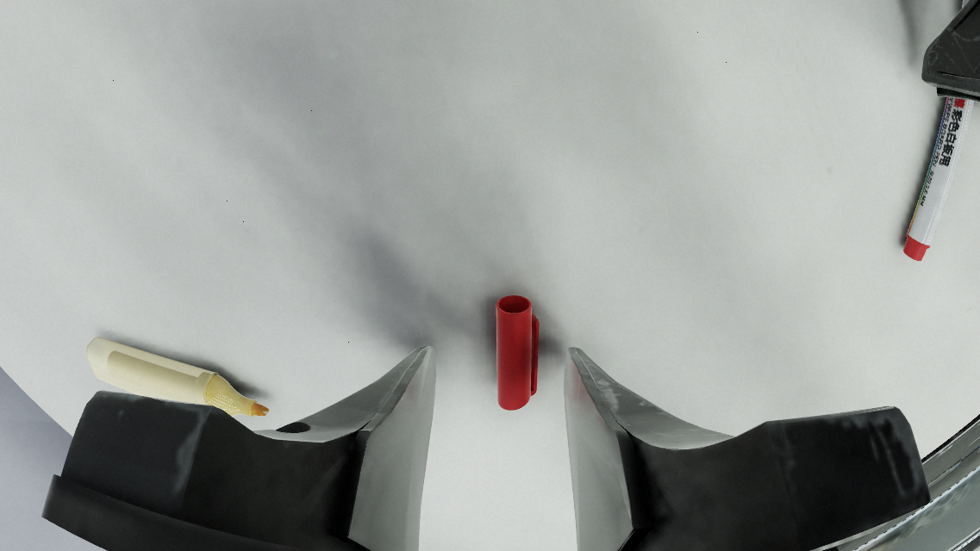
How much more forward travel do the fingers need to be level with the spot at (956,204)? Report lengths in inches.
0.9
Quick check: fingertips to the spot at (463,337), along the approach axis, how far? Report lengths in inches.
0.3
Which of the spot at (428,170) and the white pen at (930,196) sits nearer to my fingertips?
spot at (428,170)
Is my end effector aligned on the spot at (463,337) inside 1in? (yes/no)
yes
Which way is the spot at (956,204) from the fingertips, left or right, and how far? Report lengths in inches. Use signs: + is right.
7.2
